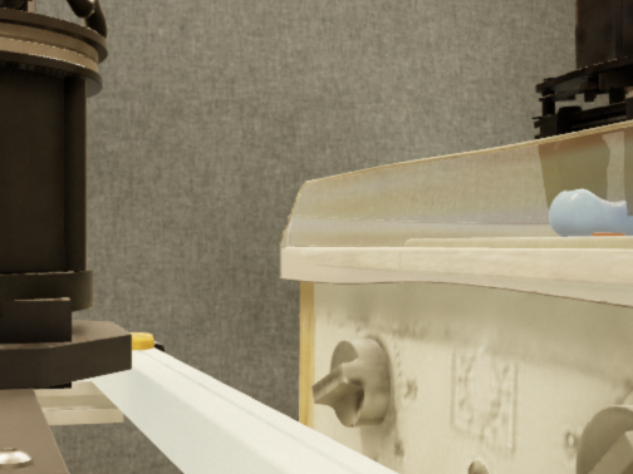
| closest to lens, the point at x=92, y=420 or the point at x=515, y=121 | the point at x=92, y=420 |
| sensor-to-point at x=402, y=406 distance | 38.6 centimetres |
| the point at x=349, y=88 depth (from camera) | 68.6 centimetres |
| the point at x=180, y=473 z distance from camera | 61.7 centimetres |
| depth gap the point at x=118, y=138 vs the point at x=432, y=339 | 25.6 centimetres |
